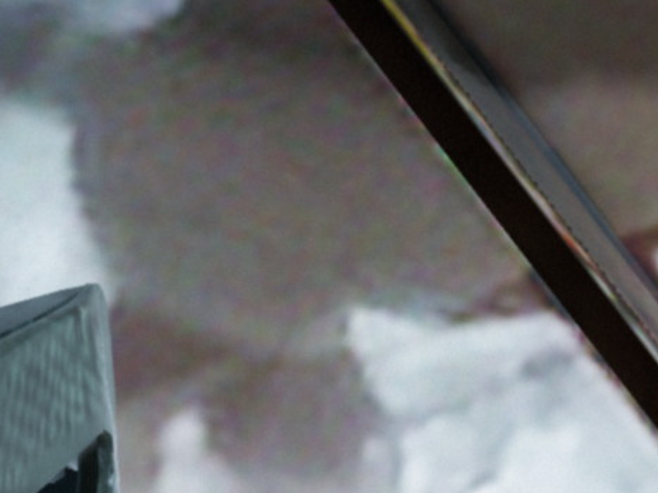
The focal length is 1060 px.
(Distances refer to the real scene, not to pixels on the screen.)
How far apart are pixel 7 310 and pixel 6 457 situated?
0.016 meters

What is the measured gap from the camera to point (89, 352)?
0.069m

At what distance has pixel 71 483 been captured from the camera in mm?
72

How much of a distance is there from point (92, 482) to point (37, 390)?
0.91 inches

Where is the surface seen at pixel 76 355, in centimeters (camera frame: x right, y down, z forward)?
(-1.6, 0.7, 6.5)

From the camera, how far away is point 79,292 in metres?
0.074

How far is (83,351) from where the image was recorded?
0.067 meters

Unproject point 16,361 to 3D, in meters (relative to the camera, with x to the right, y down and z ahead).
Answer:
(-0.016, 0.006, 0.053)

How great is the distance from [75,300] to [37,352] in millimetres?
14

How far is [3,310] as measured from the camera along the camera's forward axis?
6.6cm

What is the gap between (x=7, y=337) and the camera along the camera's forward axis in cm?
5.4

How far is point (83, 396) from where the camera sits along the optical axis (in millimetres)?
66

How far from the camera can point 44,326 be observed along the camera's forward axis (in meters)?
0.059

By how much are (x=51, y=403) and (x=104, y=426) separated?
1.1 cm

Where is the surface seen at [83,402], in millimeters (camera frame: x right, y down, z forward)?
(-15, 10, 66)

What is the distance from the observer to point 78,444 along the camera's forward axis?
0.064 meters
